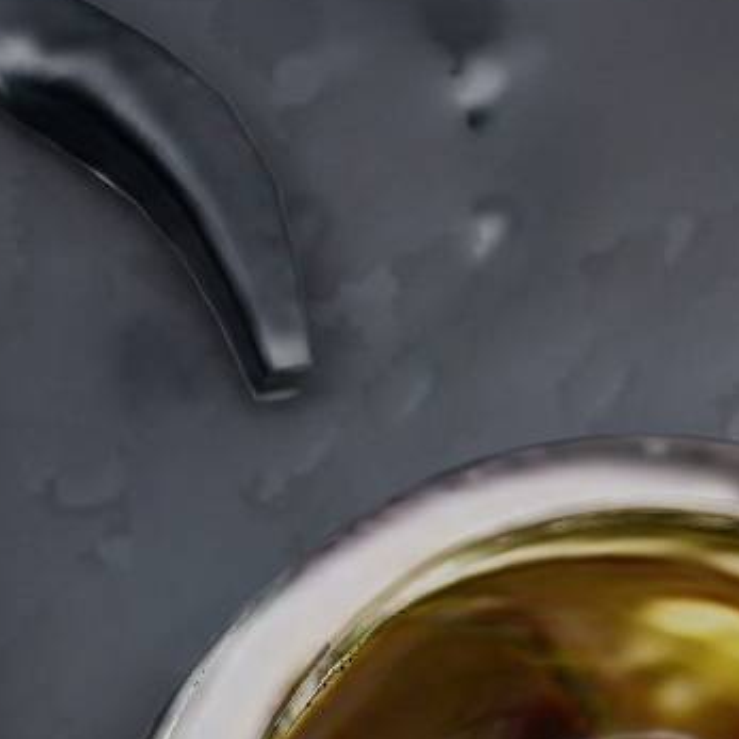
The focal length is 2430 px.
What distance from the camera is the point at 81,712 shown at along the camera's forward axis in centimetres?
28.8

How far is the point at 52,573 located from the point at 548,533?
8.5 centimetres

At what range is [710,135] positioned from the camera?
1.101ft

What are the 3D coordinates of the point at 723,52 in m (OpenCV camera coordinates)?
(0.049, -0.043, 0.341)

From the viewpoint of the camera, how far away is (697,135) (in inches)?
13.20

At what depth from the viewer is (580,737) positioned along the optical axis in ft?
0.867

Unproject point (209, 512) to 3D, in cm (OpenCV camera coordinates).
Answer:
(-2.0, 1.8, 30.1)

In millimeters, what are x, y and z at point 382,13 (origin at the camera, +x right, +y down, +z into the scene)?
(2, -48, 333)

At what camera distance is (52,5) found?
301mm

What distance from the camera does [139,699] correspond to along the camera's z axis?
0.953 ft

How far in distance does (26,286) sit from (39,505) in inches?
1.15

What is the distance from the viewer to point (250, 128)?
0.322 metres

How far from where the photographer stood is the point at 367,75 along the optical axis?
329 mm

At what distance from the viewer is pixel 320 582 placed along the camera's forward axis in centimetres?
22.0
